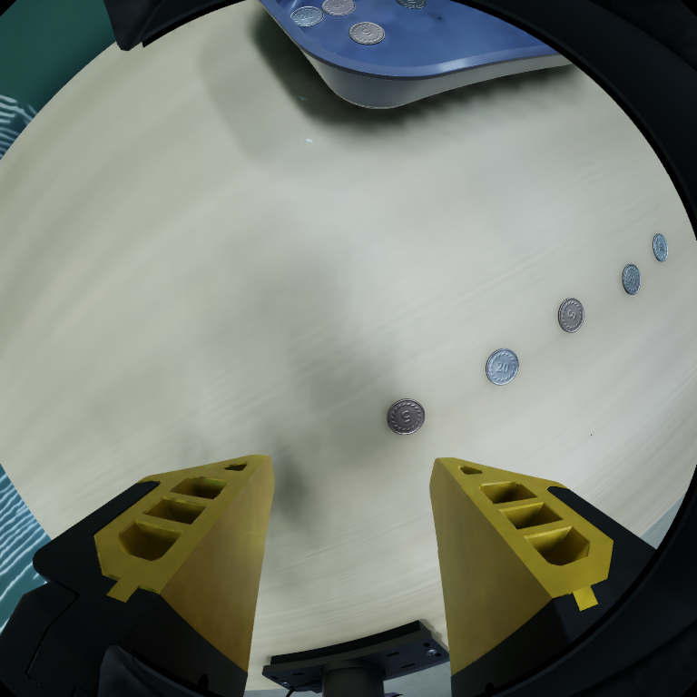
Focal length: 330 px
Checking alignment with the coin at (400,412): does the arm go left or right?

right

Please report the up or down distance, in the wrist camera image, between the gripper's pointing line and the surface at (381,4). Measure in inches.

9.3 up

how far is the surface at (488,150) off the gripper line vertically in the hand cam
Measure in inches.

4.6 up

Can you confirm the surface at (488,150) lies to the right of the end effector? True or false?

true

Is the surface at (381,4) located on the left relative to the gripper in this image? True or false?

false

how far left or right do the fingers have to go to be in line with the surface at (334,349)
Measure in inches.

0.4 left

Estimate how much forward motion is left before the fingertips draw level with the coin at (400,412). Measure in inches.

3.8

